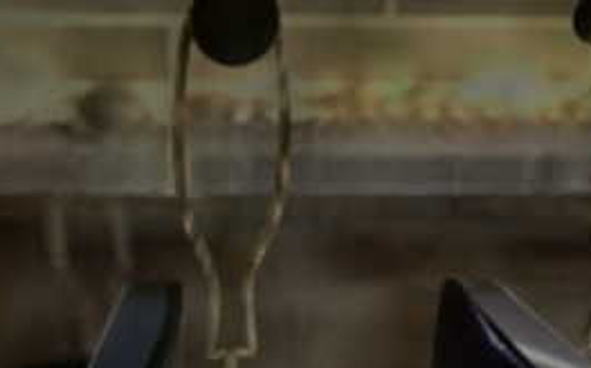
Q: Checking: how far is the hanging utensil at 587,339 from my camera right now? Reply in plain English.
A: Maybe 16.5 cm.
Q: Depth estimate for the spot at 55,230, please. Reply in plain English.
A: Maybe 19.7 cm.
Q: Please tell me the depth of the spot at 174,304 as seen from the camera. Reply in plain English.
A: Maybe 7.0 cm.
